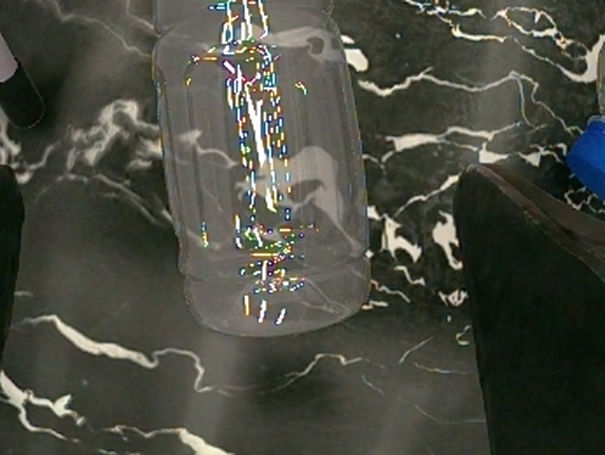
Does the camera see pixel 389,140 at a greater distance than the clear plastic bottle at 280,160? True or false?
Answer: true
is pixel 486,186 more distant from the lens than pixel 123,389
True or false?
Answer: false
What's the z-distance of pixel 401,368 from the camera in centimetres?
Answer: Pixel 401,368 sits about 22.6 cm away.
I want to know how far pixel 478,62 is from the camera. I need it in centimetres.
Answer: Roughly 20.9 cm.
